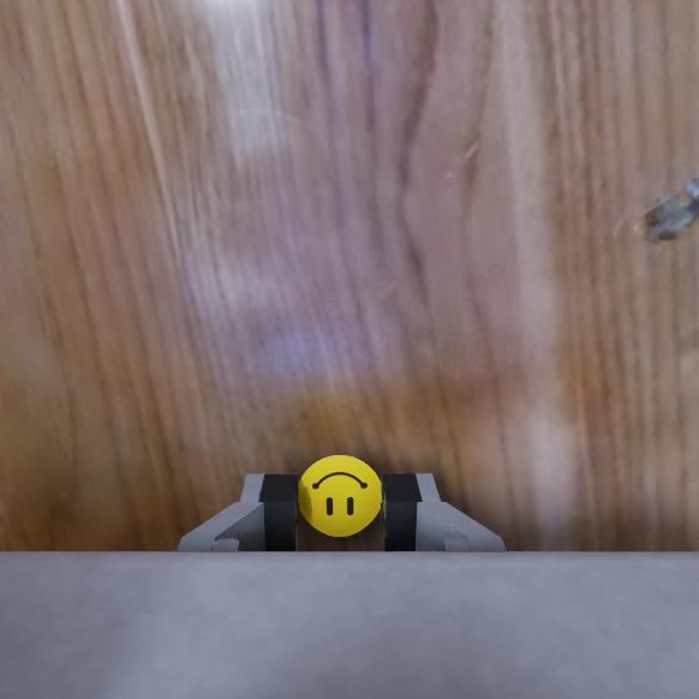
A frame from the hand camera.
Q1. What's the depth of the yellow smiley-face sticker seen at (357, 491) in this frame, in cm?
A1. 17.6

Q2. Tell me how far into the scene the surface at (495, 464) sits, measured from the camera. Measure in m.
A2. 0.215

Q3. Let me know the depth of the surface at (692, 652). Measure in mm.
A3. 103

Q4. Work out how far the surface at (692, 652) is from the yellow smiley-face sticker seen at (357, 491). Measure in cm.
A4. 9.2

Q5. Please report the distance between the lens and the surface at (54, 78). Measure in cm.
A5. 17.1

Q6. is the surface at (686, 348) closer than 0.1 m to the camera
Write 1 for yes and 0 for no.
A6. 0

